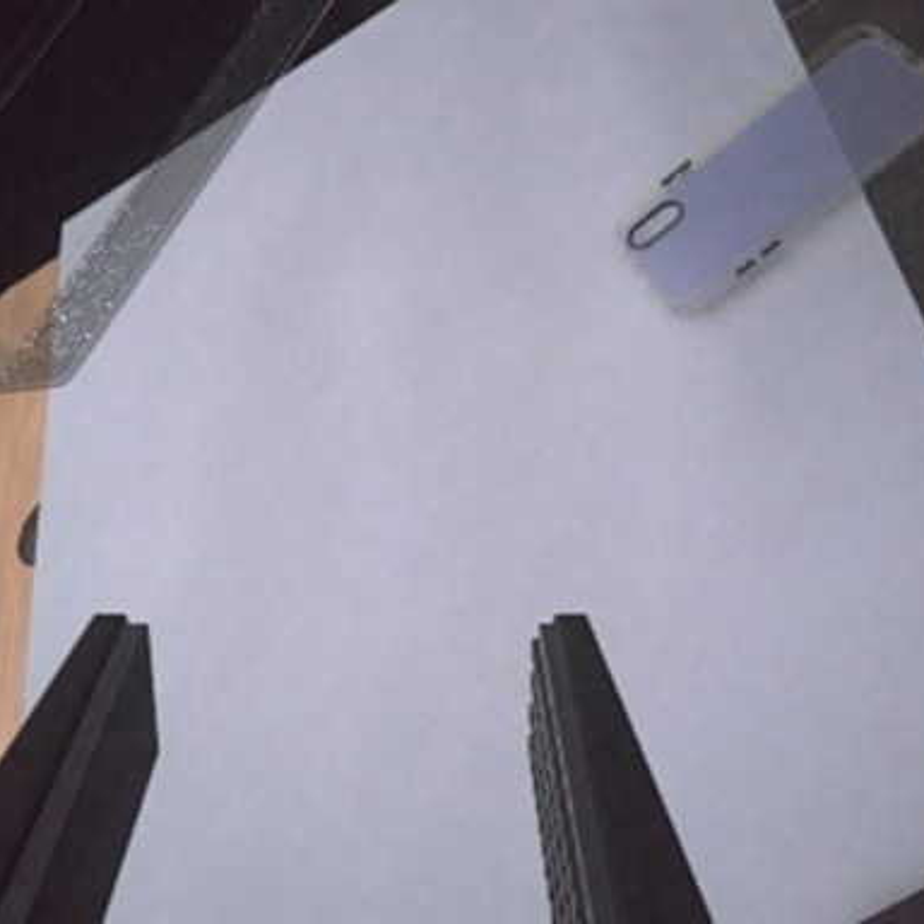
At its longest, the translucent lavender phone case at (790, 174) measures roughly 5.9 inches.
Between the clear plastic tray at (85, 220) and the translucent lavender phone case at (790, 174), the lens is nearest to the clear plastic tray.
The distance separating the clear plastic tray at (85, 220) and the translucent lavender phone case at (790, 174) is roughly 12.2 inches.
